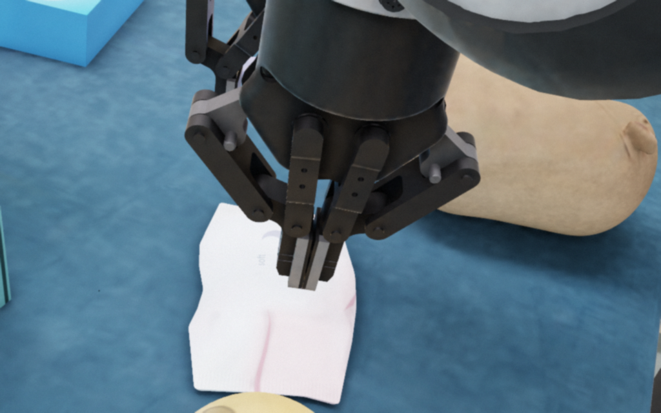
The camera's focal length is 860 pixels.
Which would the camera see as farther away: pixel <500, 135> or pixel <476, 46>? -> pixel <500, 135>
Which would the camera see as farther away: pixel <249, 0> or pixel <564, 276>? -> pixel <564, 276>
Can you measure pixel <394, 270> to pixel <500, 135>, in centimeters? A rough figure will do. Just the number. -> 12
